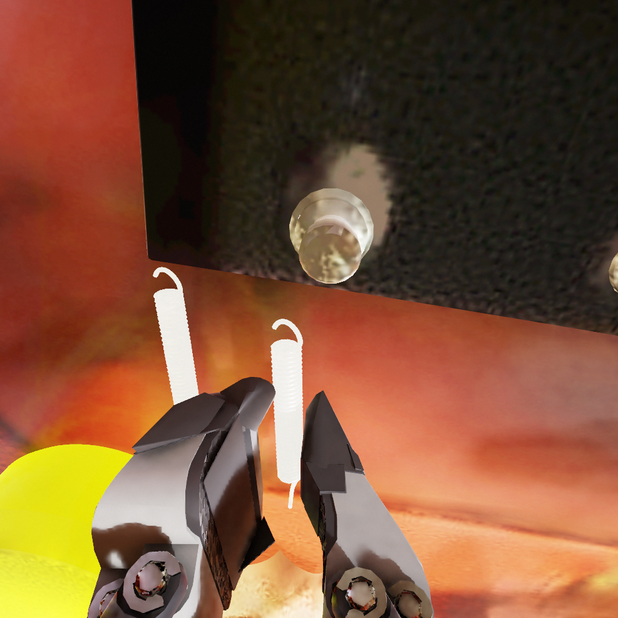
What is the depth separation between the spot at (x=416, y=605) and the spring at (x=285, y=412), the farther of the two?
0.039 meters.

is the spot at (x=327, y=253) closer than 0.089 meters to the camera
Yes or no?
Yes.

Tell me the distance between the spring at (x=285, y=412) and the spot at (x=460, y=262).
0.061 meters.

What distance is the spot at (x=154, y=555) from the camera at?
0.071 meters.

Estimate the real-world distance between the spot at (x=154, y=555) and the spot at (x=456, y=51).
0.098 meters.

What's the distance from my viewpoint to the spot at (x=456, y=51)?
0.069 meters.

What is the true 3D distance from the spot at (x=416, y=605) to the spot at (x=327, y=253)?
0.067 meters.

